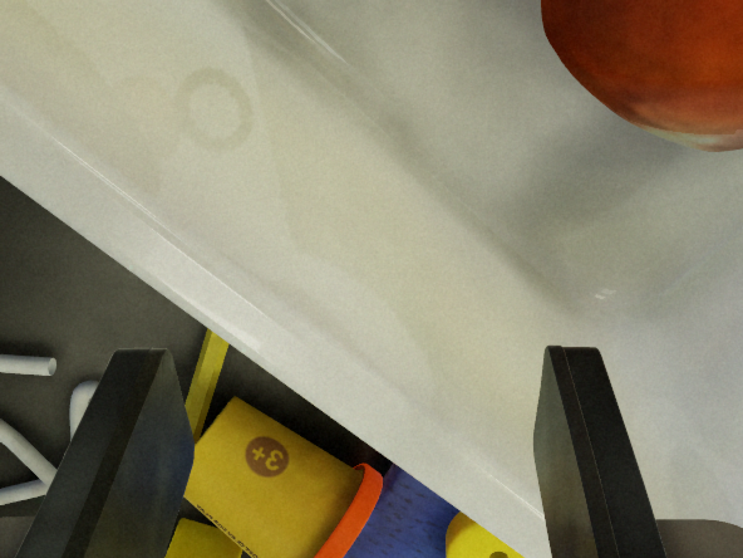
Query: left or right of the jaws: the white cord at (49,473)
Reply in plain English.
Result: To line up with the white cord at (49,473), the gripper must shift left.
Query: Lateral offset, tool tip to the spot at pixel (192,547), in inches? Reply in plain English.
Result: The left/right displacement of the spot at pixel (192,547) relative to the tool tip is 2.8 in to the left.
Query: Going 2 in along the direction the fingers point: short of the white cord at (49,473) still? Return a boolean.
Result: True
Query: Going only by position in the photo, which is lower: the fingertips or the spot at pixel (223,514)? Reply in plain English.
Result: The spot at pixel (223,514) is lower in the photo.
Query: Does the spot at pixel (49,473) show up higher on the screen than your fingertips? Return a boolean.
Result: False.
